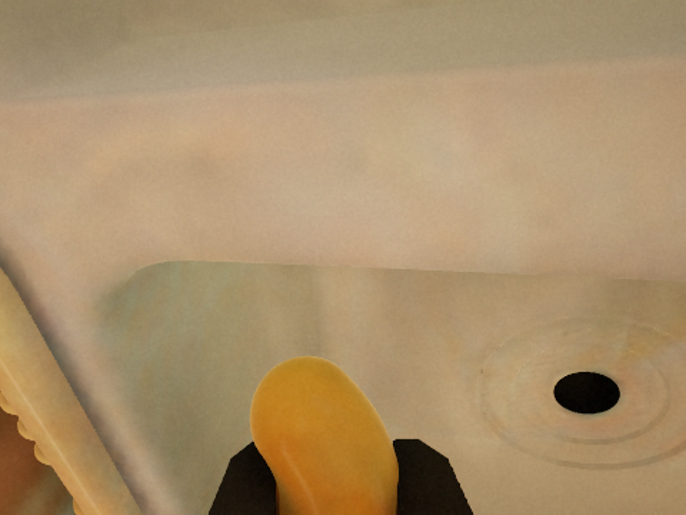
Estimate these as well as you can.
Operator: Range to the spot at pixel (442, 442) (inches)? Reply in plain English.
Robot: The camera sees the spot at pixel (442, 442) at a depth of 6.7 in.
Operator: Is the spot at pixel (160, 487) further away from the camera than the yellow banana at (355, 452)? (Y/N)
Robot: Y
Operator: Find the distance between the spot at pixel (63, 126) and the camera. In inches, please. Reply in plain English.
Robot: Looking through the camera, the spot at pixel (63, 126) is about 2.5 in away.
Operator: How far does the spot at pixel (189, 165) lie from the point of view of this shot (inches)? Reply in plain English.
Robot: Relative to the camera, the spot at pixel (189, 165) sits at a depth of 2.5 in.
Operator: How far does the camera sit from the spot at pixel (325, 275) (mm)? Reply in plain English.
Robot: The distance between the lens and the spot at pixel (325, 275) is 142 mm.
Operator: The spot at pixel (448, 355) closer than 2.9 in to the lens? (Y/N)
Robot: N
